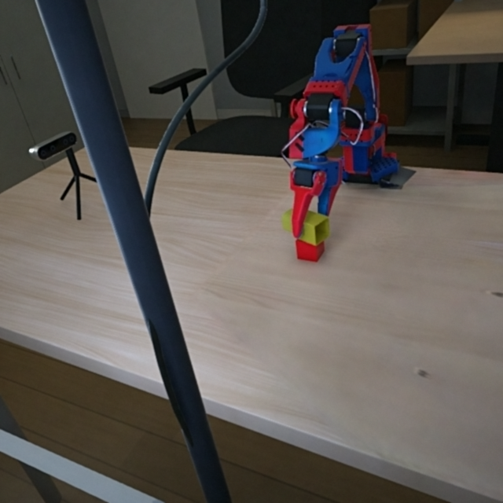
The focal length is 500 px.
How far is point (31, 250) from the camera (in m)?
0.84
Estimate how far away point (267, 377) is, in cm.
52.7
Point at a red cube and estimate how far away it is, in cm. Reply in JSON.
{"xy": [312, 254], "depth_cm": 68.5}
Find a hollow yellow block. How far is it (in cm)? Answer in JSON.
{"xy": [312, 227], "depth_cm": 65.5}
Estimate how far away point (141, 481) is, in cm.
127.9
